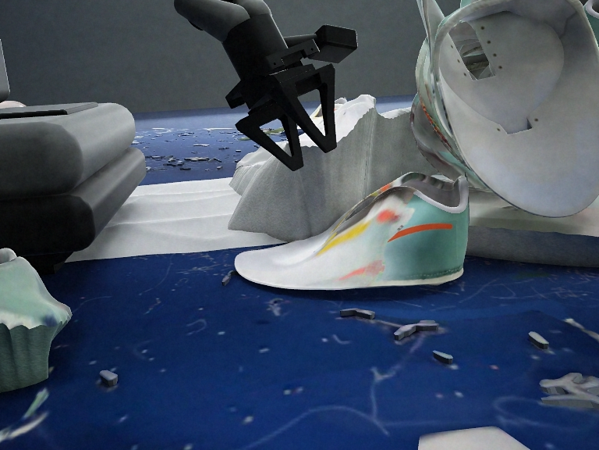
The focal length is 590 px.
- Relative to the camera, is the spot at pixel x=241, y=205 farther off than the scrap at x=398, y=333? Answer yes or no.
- yes
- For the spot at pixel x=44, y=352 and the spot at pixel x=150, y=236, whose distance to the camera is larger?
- the spot at pixel x=150, y=236
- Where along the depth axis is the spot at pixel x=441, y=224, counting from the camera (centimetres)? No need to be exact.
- approx. 64 cm
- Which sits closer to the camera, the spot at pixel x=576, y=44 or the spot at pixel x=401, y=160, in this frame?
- the spot at pixel x=576, y=44
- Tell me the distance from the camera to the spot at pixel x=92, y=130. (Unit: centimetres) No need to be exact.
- approx. 78 cm
